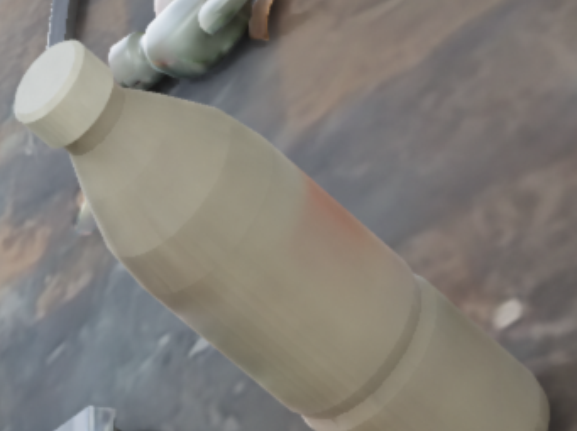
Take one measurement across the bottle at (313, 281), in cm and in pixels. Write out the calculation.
Actual size ~ 6.2 cm
Opposite edges: (240, 370), (361, 224)
Size in pixels = sqrt((361 - 240)**2 + (370 - 224)**2) = 190 px
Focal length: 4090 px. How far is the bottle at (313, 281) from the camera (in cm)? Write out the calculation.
Distance = focal length * actual size / size in pixels = 4090 * 6.2 / 190 = 133.5 cm
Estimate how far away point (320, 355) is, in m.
1.324
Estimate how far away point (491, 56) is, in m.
1.538
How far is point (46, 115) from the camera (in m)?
1.274
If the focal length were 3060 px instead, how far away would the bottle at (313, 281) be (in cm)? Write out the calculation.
Distance = focal length * actual size / size in pixels = 3060 * 6.2 / 190 = 99.9 cm
